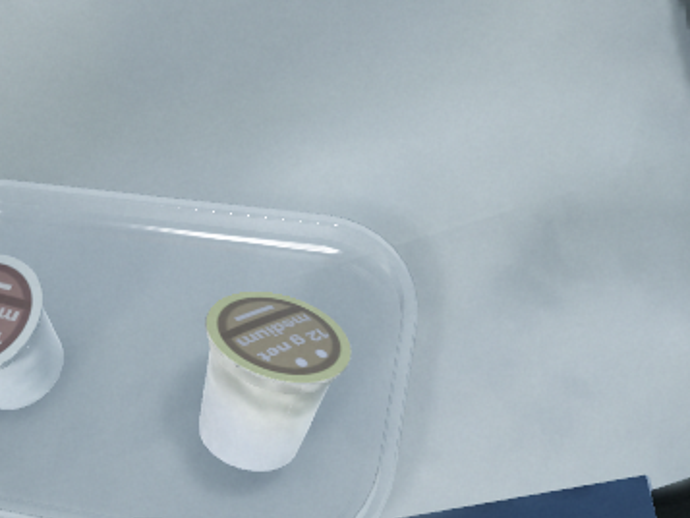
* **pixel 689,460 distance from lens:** 31.5 centimetres
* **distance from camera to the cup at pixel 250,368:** 27.4 centimetres
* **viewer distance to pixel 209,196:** 39.0 centimetres
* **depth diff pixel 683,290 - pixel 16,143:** -6.4 centimetres
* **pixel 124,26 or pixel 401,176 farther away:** pixel 124,26
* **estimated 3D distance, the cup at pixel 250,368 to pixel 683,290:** 18.0 centimetres
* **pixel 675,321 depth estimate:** 34.4 centimetres
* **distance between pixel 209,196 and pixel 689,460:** 21.9 centimetres
